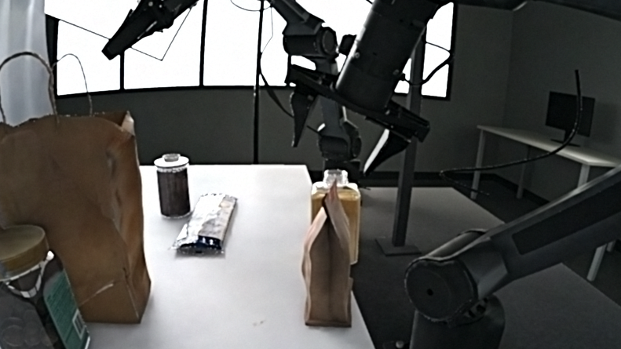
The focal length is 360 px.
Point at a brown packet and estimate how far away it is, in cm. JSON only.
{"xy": [322, 286], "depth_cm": 42.5}
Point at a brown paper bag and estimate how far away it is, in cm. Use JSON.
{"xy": [42, 179], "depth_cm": 28.3}
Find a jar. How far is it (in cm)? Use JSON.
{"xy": [38, 307], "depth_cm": 22.9}
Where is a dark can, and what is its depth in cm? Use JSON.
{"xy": [175, 200], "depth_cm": 69.1}
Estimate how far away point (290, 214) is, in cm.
78.3
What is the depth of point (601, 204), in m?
0.202
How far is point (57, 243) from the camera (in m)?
0.304
